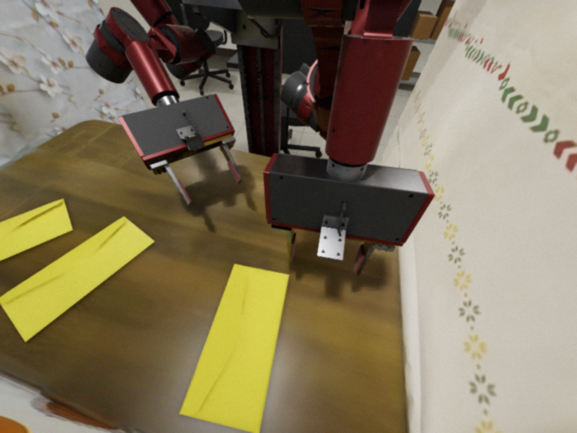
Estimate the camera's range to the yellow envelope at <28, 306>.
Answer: Around 0.352 metres
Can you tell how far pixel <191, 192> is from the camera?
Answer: Around 0.533 metres
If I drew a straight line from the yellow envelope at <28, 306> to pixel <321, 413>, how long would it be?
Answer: Around 0.498 metres
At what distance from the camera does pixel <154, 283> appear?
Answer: Around 0.390 metres
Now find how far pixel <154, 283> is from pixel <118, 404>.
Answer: Around 0.167 metres
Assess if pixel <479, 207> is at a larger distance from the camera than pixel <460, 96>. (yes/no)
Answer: No
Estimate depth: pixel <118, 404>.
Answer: Around 0.289 metres
